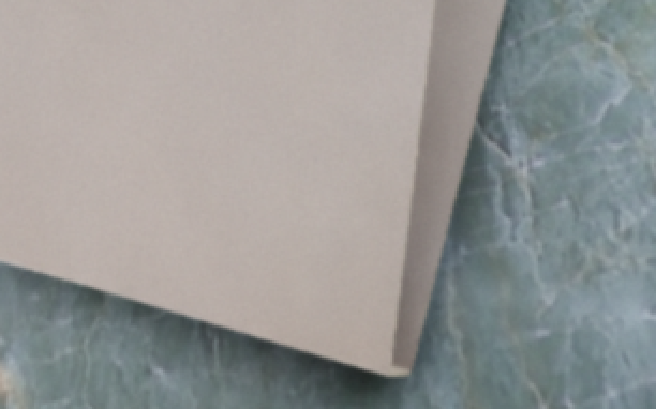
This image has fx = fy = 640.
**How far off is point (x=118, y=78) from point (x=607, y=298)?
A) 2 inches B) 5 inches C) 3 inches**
B) 5 inches

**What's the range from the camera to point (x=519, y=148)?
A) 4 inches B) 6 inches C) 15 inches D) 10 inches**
B) 6 inches

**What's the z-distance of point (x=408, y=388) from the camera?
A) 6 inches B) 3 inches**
A) 6 inches

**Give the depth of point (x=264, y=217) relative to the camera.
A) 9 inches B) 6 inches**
B) 6 inches

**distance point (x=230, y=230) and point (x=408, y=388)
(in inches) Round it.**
2 inches

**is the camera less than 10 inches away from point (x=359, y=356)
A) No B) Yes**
B) Yes

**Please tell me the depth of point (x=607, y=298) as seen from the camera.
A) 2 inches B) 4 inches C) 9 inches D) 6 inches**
D) 6 inches

